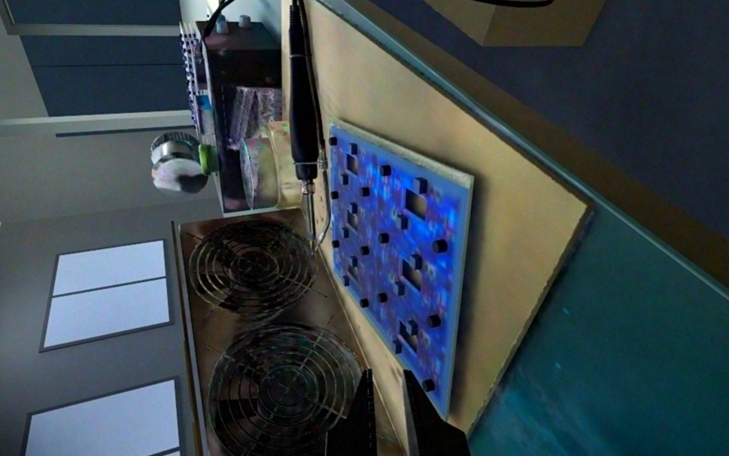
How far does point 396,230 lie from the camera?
0.757 feet

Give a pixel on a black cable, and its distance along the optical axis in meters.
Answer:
(536,4), 0.324 meters

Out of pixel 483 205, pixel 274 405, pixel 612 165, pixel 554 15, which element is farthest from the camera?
pixel 554 15

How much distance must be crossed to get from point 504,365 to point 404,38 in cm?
17.2

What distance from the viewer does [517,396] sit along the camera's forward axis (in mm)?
174

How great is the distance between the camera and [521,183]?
5.86 inches

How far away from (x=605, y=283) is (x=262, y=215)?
1.154ft

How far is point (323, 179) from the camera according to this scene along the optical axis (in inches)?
13.59

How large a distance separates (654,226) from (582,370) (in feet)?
0.171

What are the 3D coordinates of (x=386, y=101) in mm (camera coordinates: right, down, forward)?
(12, -69, 233)

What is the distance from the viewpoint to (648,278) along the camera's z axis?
0.116 metres

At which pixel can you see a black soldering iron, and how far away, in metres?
(308,111), 0.339 metres

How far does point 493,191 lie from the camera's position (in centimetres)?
16.3

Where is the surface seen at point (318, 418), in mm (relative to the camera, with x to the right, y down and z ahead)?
(-33, 137, 306)

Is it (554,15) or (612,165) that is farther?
(554,15)

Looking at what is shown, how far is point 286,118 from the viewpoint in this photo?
0.450 metres

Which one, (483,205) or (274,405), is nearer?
(483,205)

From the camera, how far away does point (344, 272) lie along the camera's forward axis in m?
0.326
